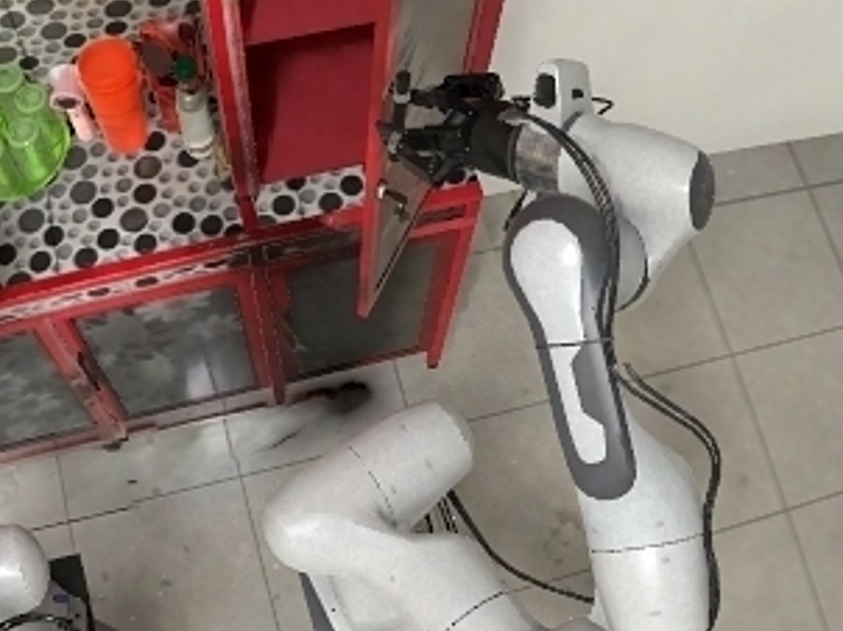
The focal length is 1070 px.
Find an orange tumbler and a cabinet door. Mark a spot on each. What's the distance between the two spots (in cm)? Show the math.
Orange tumbler: at (127, 115), depth ≈ 152.2 cm
Cabinet door: at (138, 381), depth ≈ 200.6 cm
Difference across the image ≈ 42.2 cm
Depth difference = 200.6 - 152.2 = 48.4 cm
Distance = sqrt(difference across the image^2 + depth difference^2) = sqrt(42.2^2 + 48.4^2) = 64.2 cm
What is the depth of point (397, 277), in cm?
191.4
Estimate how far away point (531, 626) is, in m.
1.05
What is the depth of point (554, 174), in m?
0.96
